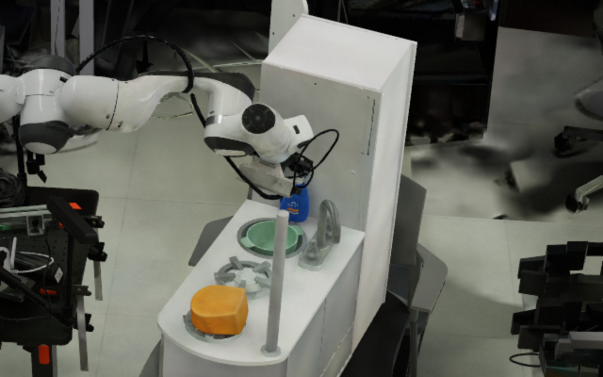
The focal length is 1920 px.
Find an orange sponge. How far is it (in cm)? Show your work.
Location: (231, 305)
Endpoints: (190, 309), (248, 309)
Apparent span = 248 - 190 = 58 px
Actual span ~ 13.0 cm
Depth = focal length * actual span / apparent span = 1920 * 13.0 / 58 = 430.3 cm
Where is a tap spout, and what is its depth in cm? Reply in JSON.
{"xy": [322, 217], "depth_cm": 434.8}
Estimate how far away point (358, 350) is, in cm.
480.4
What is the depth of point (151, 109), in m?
4.113
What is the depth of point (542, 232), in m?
6.083
